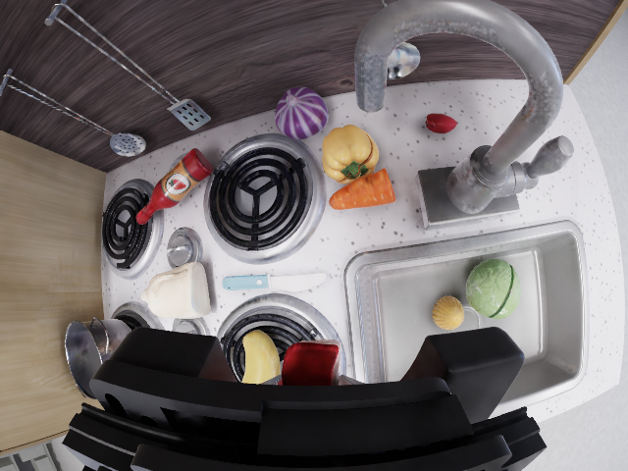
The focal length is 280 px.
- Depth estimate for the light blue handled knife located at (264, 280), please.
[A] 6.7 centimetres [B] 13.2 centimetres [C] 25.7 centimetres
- [C] 25.7 centimetres
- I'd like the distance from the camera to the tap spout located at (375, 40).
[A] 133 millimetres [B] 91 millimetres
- [B] 91 millimetres
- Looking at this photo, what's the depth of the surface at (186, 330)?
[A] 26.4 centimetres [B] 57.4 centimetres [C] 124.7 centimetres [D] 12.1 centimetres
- [A] 26.4 centimetres
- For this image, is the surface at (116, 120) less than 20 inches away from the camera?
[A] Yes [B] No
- [A] Yes
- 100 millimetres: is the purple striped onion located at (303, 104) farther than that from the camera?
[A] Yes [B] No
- [A] Yes
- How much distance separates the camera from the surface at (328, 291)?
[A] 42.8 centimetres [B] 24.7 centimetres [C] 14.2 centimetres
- [B] 24.7 centimetres
